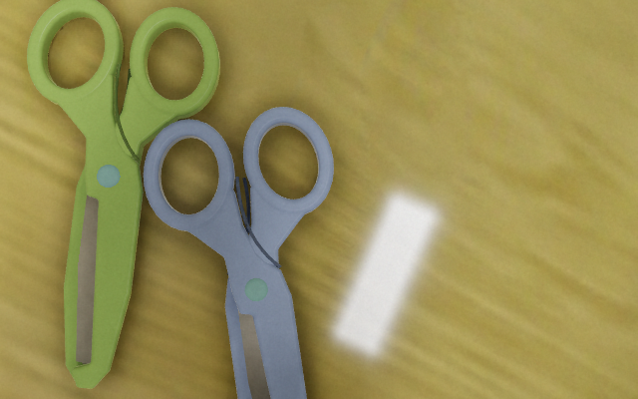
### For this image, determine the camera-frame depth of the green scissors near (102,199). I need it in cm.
Approx. 21.4 centimetres.

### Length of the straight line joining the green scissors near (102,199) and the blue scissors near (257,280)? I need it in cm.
Approx. 5.8 centimetres.

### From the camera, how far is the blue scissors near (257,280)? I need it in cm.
Approx. 21.4 centimetres.

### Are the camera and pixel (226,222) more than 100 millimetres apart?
Yes.

